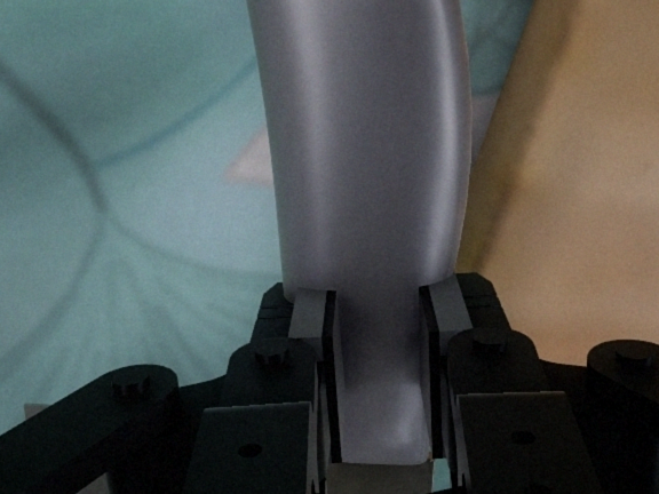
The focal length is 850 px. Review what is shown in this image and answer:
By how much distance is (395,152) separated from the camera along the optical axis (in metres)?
0.126

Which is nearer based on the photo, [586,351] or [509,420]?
[509,420]

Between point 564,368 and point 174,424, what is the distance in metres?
0.054

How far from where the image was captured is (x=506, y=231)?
203 millimetres

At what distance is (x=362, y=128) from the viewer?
4.90 inches

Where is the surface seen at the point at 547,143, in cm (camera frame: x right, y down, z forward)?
(5.1, -2.4, 19.5)

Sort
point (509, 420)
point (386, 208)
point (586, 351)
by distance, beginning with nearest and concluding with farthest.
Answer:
point (509, 420), point (386, 208), point (586, 351)

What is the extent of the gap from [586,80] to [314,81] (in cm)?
9.2

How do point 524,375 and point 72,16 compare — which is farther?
point 72,16

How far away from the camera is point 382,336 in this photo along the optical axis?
14.5cm

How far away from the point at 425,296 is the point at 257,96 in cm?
6.7

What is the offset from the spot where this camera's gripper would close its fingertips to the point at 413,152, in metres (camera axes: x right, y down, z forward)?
(0.003, -0.027, -0.029)

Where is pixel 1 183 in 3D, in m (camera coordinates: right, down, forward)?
(-0.063, -0.012, 0.165)

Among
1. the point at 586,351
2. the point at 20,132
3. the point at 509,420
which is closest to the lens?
the point at 509,420

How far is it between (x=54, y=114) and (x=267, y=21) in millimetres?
54

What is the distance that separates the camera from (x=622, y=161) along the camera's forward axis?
0.206 m

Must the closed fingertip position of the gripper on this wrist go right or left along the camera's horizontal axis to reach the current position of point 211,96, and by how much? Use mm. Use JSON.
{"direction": "left", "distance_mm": 33}

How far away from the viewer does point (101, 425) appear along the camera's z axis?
0.104 m

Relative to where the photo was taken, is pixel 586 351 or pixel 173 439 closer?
pixel 173 439

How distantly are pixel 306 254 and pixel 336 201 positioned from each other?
12 mm

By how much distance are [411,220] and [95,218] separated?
79mm

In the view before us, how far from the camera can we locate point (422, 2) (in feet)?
0.384

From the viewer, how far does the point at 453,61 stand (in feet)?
0.402

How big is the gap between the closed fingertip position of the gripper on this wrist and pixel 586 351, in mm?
102

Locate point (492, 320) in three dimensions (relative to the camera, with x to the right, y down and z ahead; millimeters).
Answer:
(26, 12, 135)

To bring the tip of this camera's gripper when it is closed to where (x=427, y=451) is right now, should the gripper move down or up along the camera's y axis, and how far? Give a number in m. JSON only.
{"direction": "down", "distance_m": 0.028}

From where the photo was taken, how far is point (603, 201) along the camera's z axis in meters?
0.210
